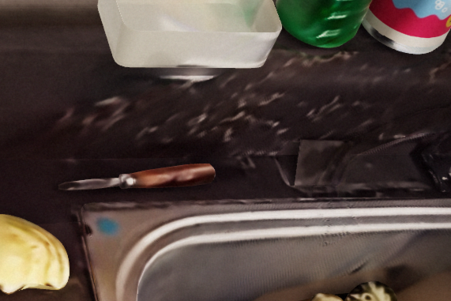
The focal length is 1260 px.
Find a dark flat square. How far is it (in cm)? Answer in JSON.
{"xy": [317, 155], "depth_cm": 130.8}
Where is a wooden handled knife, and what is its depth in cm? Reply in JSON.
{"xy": [136, 180], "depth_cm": 123.2}
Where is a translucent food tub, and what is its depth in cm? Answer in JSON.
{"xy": [230, 14], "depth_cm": 123.4}
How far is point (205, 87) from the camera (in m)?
1.223
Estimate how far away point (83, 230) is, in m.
1.191
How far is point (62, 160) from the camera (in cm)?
125.0
